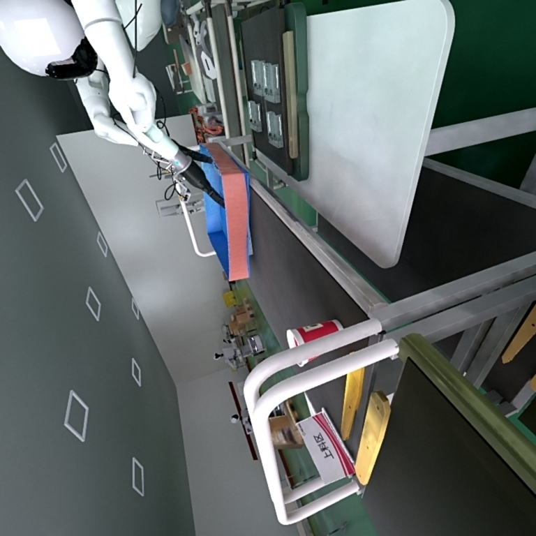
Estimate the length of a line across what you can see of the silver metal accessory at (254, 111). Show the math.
Actual size: about 13.8 cm
Edges: (253, 101), (256, 131)
Apparent size = sqrt((256 - 253)^2 + (131 - 101)^2) = 30 px
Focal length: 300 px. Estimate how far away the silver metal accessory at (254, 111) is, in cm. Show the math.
Depth = focal length * actual size / apparent size = 300 * 13.8 / 30 = 138.0 cm
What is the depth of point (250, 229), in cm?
132.1
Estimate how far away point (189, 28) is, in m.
2.19
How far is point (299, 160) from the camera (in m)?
1.11
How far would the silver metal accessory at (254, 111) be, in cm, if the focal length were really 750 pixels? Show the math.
Depth = focal length * actual size / apparent size = 750 * 13.8 / 30 = 345.0 cm
